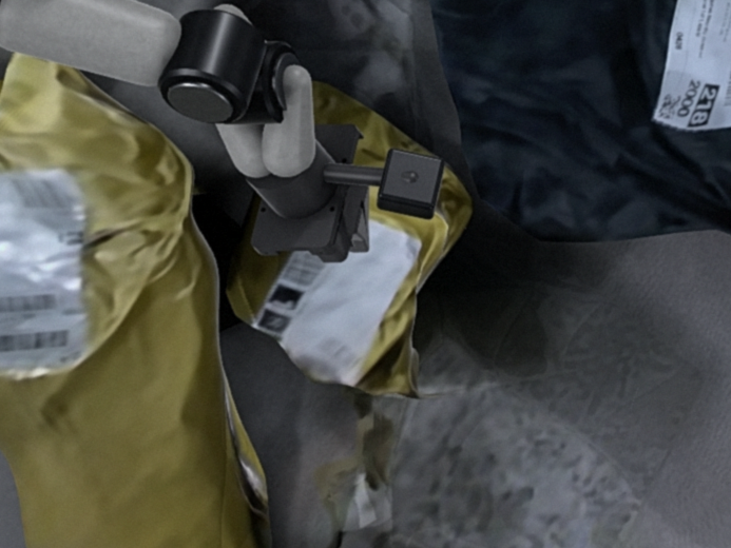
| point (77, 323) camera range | 7.8 ft |
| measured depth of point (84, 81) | 8.0 ft |
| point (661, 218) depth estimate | 8.0 ft |
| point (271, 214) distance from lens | 7.6 ft |
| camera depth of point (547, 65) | 8.1 ft |
